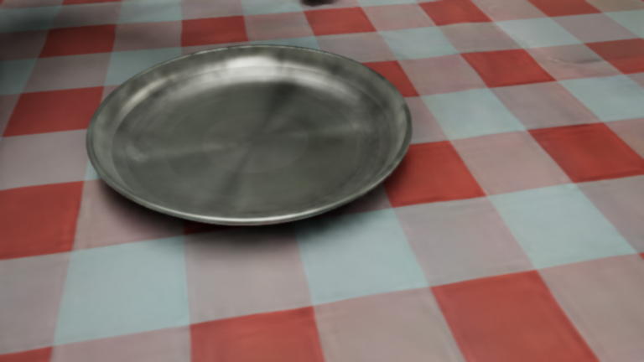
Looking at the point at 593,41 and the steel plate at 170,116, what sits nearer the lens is the steel plate at 170,116.
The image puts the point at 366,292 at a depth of 18.8 cm.
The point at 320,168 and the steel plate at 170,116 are 8.2 cm apart.
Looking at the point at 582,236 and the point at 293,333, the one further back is the point at 582,236.
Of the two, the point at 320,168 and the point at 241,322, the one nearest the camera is the point at 241,322.
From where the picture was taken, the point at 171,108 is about 27.1 cm away.
